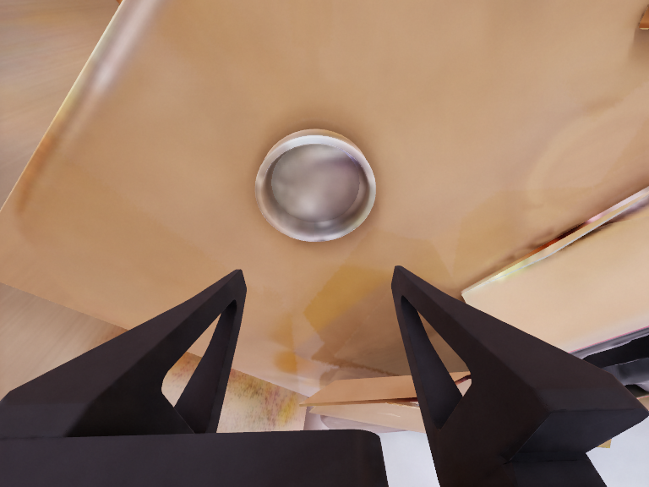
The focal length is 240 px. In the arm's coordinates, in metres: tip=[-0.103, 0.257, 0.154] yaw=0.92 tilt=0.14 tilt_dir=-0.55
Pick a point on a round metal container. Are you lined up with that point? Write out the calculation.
Round metal container: pixel (335, 183)
Spot straight below the gripper: (316, 195)
Gap right in the image ≈ 0.013 m
Gap up in the image ≈ 0.010 m
Image right, in the arm's axes = (cos(yaw), sin(yaw)) = (cos(0.92), sin(0.92)) = (0.606, 0.796)
Image up, in the arm's axes = (-sin(yaw), cos(yaw)) = (-0.796, 0.606)
Move = gap right * image right + gap up * image up = 0.013 * (0.606, 0.796) + 0.010 * (-0.796, 0.606) = (0.000, 0.016) m
Goal = tip + move = (-0.103, 0.257) + (0.000, 0.016) = (-0.103, 0.273) m
Distance to move = sqrt(0.000^2 + 0.016^2) = 0.016 m
Lined up (within 0.02 m)? 0.016 < 0.02, so yes
